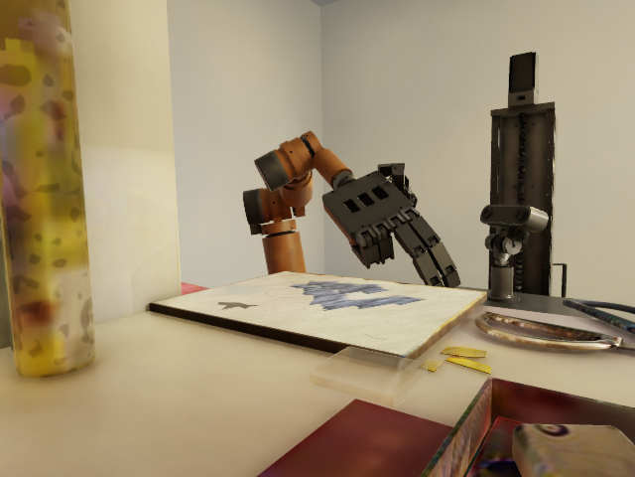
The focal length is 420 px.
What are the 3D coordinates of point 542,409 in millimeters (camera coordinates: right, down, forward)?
(93, 71, 173)

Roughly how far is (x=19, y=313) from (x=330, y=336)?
189 mm

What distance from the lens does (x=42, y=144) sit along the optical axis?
0.238 m

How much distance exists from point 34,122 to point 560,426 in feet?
0.946

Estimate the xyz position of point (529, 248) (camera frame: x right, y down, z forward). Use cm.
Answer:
(52.5, 2.6, 104.2)

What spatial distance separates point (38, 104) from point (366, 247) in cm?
53.8

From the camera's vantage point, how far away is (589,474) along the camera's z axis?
0.386 feet

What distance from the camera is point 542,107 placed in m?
0.963

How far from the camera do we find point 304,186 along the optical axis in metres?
0.975

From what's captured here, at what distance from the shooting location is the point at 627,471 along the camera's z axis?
11.9cm

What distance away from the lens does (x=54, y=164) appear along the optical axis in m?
0.243

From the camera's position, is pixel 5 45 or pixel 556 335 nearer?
pixel 5 45

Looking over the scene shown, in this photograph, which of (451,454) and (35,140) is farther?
(35,140)

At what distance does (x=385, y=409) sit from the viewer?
19.1 centimetres

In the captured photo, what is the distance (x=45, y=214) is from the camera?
0.791ft

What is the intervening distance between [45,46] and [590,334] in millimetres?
384

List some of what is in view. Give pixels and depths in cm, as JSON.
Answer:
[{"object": "yellow strip", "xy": [453, 358], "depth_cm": 26.4}, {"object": "metal scissors", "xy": [585, 343], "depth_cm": 27.1}, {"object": "clear plastic case", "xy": [347, 378], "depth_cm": 21.8}]
